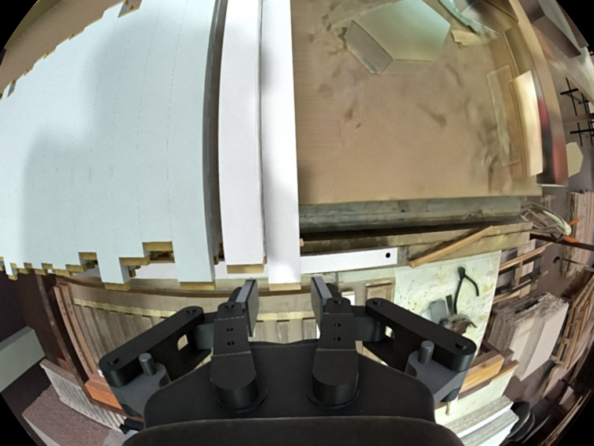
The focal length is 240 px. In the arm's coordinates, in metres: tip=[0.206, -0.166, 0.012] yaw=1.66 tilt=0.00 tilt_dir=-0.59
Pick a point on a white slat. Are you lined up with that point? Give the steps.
White slat: at (278, 133)
Where the gripper would land: (284, 286)
Offset right in the image ~ 0.000 m
Offset up in the image ~ 0.105 m
Image right, in the arm's axes = (cos(yaw), sin(yaw)) = (cos(1.66), sin(1.66)) = (-0.089, 0.996)
Image up, in the arm's axes = (-sin(yaw), cos(yaw)) = (-0.996, -0.089)
Move = offset right * image right + offset up * image up = 0.000 * (-0.089, 0.996) + 0.105 * (-0.996, -0.089) = (-0.105, -0.009) m
Goal = tip + move = (0.206, -0.166) + (-0.105, -0.009) = (0.101, -0.175) m
Length of the move = sqrt((-0.105)**2 + (-0.009)**2) = 0.105 m
Lined up (within 0.02 m)? 0.105 >= 0.02, so no
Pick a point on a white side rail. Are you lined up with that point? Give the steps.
White side rail: at (349, 263)
Where the gripper would land: (284, 286)
Offset right in the image ~ 0.083 m
Offset up in the image ~ -0.026 m (measured in the arm's xy plane; from this camera angle, the point appears above the landing spot)
Image right, in the arm's axes = (cos(yaw), sin(yaw)) = (cos(1.66), sin(1.66)) = (-0.089, 0.996)
Image up, in the arm's axes = (-sin(yaw), cos(yaw)) = (-0.996, -0.089)
Move = offset right * image right + offset up * image up = 0.083 * (-0.089, 0.996) + (-0.026) * (-0.996, -0.089) = (0.019, 0.085) m
Goal = tip + move = (0.206, -0.166) + (0.019, 0.085) = (0.225, -0.081) m
Length of the move = sqrt(0.019**2 + 0.085**2) = 0.087 m
Lined up (within 0.02 m)? 0.087 >= 0.02, so no
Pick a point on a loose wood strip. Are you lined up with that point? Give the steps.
Loose wood strip: at (452, 246)
Where the gripper would land: (284, 286)
Offset right in the image ~ 0.265 m
Offset up in the image ~ -0.020 m (measured in the arm's xy plane; from this camera angle, the point appears above the landing spot)
Image right, in the arm's axes = (cos(yaw), sin(yaw)) = (cos(1.66), sin(1.66)) = (-0.089, 0.996)
Image up, in the arm's axes = (-sin(yaw), cos(yaw)) = (-0.996, -0.089)
Move = offset right * image right + offset up * image up = 0.265 * (-0.089, 0.996) + (-0.020) * (-0.996, -0.089) = (-0.004, 0.266) m
Goal = tip + move = (0.206, -0.166) + (-0.004, 0.266) = (0.202, 0.100) m
Length of the move = sqrt((-0.004)**2 + 0.266**2) = 0.266 m
Lined up (within 0.02 m)? 0.266 >= 0.02, so no
